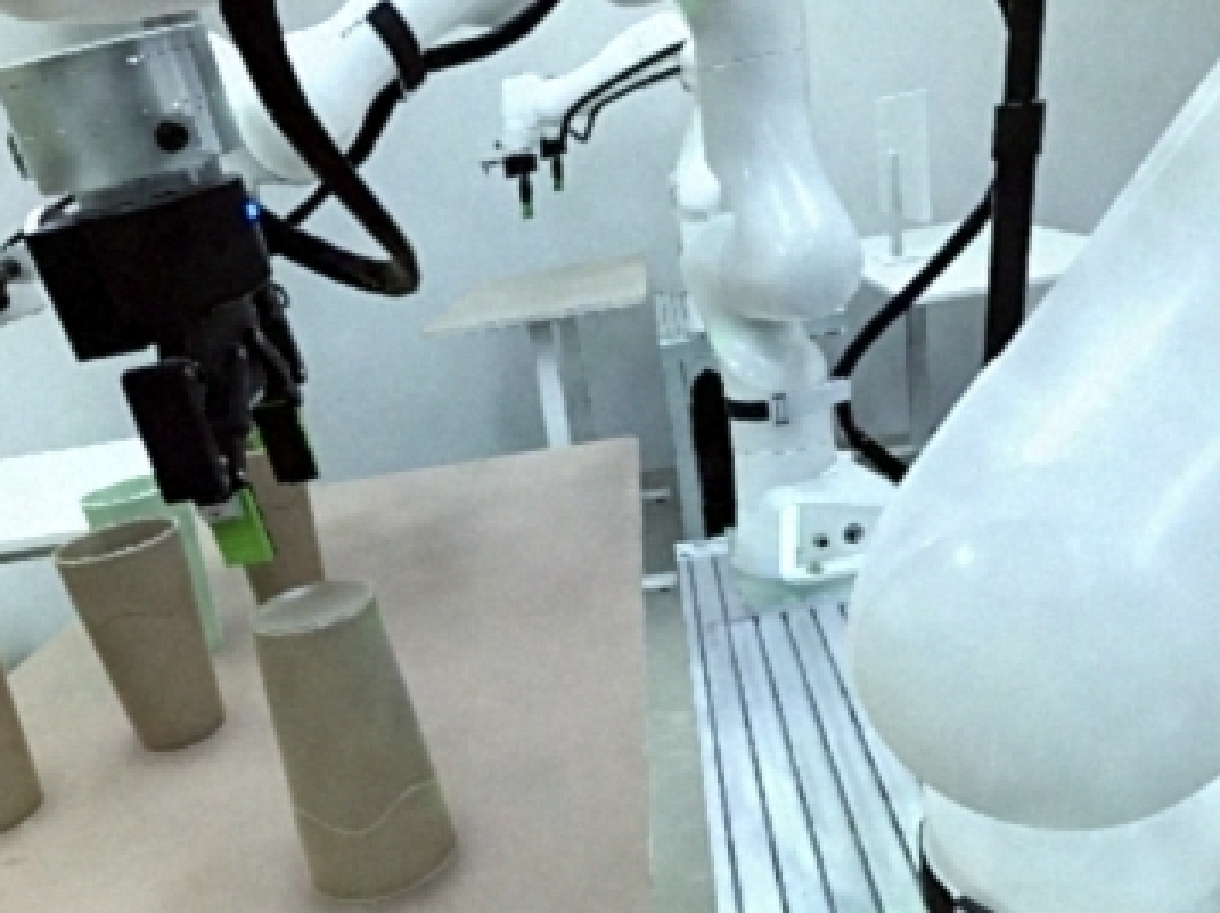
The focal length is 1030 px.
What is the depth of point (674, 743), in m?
2.328
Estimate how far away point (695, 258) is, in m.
1.133
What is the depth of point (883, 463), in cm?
121.2
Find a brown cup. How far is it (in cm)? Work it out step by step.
Position in the image: (377, 740)
Opposite edges: (317, 581), (392, 898)
Apparent span = √((392 - 317)² + (898 - 581)²) = 326 px
Physical span ≈ 17.6 cm
Depth = focal length · physical span / apparent span = 1030 · 17.6 / 326 = 55.6 cm
